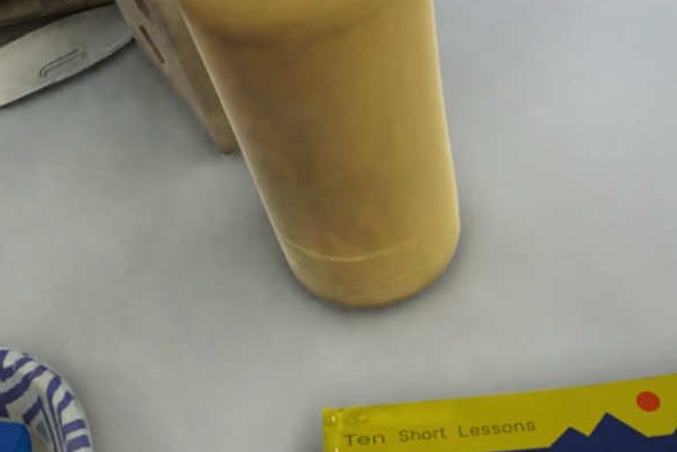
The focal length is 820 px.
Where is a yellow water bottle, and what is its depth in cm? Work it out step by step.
Position in the image: (321, 149)
Edge pixels: (234, 134), (440, 71)
Size in the image = √((440 - 234)² + (134 - 71)²) = 215 px
Real size ≈ 8.4 cm
Distance from the camera = focal length × real size / size in the image = 820 × 8.4 / 215 = 32.0 cm
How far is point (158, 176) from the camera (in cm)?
49.6
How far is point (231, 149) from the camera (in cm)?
48.9
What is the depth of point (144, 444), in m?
0.391
